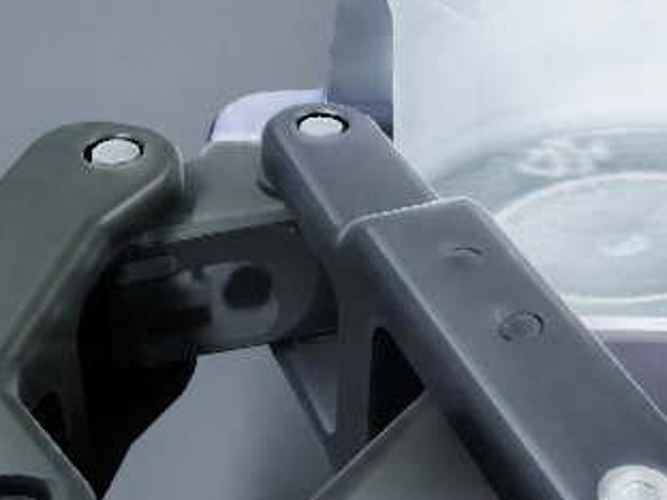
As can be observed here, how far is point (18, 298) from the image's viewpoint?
96mm

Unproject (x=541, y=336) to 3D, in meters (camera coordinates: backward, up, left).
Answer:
(-0.085, -0.006, -0.015)

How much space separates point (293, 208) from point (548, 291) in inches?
1.19

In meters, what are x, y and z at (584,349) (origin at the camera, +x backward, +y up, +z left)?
(-0.084, -0.007, -0.017)

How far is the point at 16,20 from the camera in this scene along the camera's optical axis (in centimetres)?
20.2

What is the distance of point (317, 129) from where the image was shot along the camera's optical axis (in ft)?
0.388

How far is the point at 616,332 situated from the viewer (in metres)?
0.097

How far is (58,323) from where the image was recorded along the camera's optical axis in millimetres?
99

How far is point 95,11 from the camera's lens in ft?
0.665

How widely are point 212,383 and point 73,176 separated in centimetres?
6.9

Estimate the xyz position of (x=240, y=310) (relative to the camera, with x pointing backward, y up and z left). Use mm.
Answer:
(-122, -6, 9)

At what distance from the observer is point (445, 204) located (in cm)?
10.0

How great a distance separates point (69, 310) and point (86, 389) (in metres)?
0.023

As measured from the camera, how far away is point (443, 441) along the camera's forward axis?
8.6 centimetres

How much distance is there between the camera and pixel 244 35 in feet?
0.658
